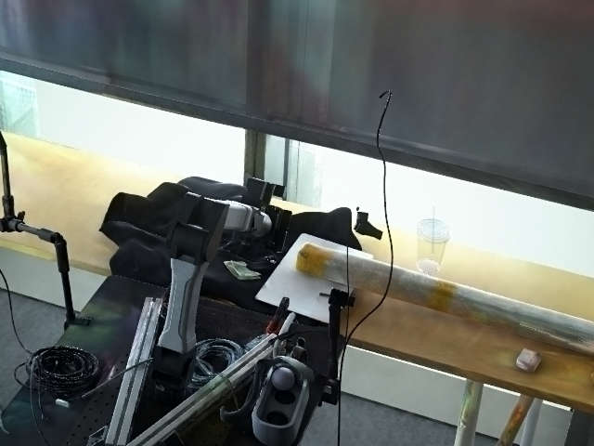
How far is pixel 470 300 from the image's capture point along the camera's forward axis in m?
2.682

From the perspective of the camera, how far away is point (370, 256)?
288.4 cm

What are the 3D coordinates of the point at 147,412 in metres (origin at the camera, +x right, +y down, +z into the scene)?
(-0.309, 0.390, 2.364)

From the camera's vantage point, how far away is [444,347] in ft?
8.692

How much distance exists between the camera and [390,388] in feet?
11.515

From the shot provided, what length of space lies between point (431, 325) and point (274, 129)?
0.699 metres

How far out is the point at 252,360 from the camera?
245.0 cm

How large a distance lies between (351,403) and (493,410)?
429mm

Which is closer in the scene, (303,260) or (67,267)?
(67,267)

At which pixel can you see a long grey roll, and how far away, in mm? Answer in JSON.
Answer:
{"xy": [548, 321], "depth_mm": 2643}

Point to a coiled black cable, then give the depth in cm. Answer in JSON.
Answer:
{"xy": [92, 381], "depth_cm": 241.9}

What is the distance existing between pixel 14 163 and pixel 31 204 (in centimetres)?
21.3

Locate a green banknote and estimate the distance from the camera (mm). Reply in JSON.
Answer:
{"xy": [234, 267], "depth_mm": 2788}

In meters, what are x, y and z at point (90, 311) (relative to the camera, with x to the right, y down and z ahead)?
(-0.474, 0.203, 2.629)

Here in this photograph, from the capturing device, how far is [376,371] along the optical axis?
3.571 meters

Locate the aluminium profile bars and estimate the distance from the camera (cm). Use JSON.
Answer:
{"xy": [189, 412], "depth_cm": 231.5}

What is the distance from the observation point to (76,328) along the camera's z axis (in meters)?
2.580

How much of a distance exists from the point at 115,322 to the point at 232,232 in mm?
455

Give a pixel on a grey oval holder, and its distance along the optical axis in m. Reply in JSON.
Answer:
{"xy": [271, 424], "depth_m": 2.263}

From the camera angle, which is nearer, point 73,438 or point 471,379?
point 73,438

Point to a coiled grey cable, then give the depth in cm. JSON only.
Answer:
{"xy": [239, 350], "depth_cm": 250.8}

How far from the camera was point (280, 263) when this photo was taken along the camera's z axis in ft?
9.295
